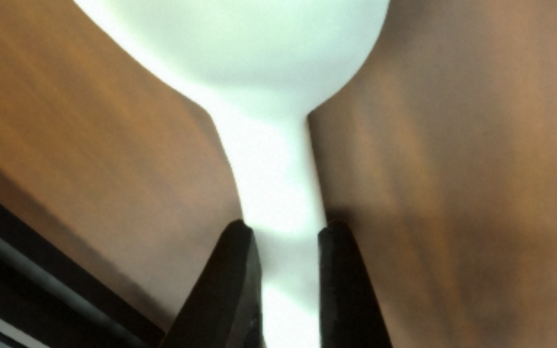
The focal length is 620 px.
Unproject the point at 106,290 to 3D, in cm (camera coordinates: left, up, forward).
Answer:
(4.2, -2.8, 15.9)

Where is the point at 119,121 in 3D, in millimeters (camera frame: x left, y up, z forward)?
(24, 8, 99)

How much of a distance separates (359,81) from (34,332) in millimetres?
94

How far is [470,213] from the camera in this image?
0.104 meters

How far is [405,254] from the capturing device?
120 millimetres

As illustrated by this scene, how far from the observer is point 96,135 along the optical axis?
103 mm

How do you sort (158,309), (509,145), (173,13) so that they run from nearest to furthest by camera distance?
1. (173,13)
2. (509,145)
3. (158,309)

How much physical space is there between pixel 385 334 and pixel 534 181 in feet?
0.116

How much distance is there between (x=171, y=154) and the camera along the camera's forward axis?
0.104 metres

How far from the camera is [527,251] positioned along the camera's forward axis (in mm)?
111

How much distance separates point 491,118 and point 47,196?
0.277ft

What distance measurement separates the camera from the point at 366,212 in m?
0.109

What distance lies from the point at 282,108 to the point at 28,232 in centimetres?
8.6

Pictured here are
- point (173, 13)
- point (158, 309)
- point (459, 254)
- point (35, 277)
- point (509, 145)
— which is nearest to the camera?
point (173, 13)

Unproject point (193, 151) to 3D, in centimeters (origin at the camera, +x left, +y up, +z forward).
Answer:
(1.4, 0.4, 10.2)

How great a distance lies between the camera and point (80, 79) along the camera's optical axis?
0.301 ft

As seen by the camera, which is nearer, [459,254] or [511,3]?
[511,3]

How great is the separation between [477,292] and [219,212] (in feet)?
0.185

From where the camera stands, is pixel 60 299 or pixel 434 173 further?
pixel 60 299

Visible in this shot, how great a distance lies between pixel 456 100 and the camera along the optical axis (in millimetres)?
81

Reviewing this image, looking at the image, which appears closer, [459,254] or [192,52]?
[192,52]

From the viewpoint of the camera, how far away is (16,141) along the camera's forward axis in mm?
109

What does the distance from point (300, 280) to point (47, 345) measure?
6.2 cm
